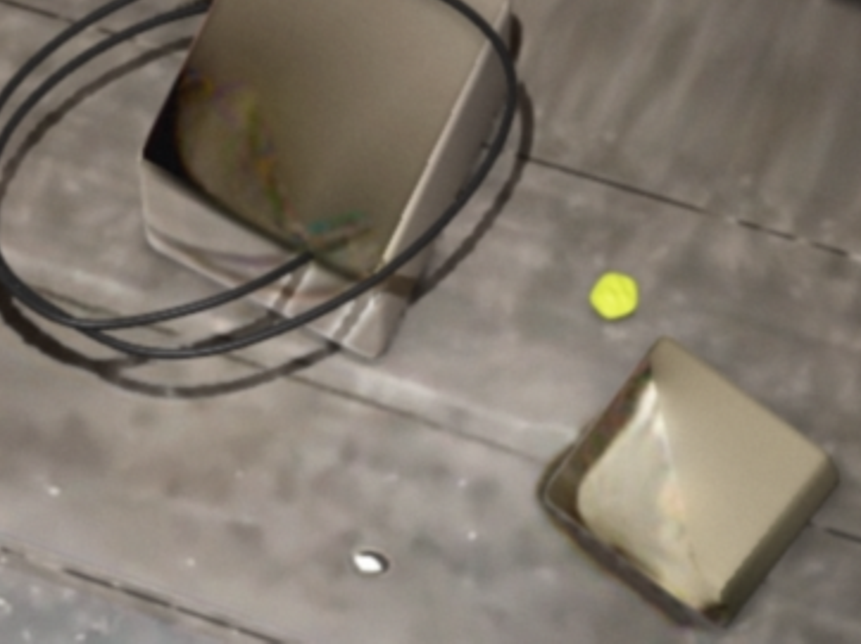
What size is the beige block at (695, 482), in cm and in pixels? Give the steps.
Physical size ≈ 12.7 cm
Edges: (601, 412), (786, 551)
Size in pixels = √((786 - 601)² + (551 - 412)²) = 231 px
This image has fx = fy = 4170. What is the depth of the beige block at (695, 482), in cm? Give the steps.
Distance from the camera = focal length · physical size / size in pixels = 4170 · 12.7 / 231 = 229.3 cm
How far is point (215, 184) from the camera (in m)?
2.334
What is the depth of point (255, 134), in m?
2.351
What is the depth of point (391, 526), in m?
2.308
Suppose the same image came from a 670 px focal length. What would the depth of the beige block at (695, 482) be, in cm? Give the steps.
Distance from the camera = focal length · physical size / size in pixels = 670 · 12.7 / 231 = 36.8 cm
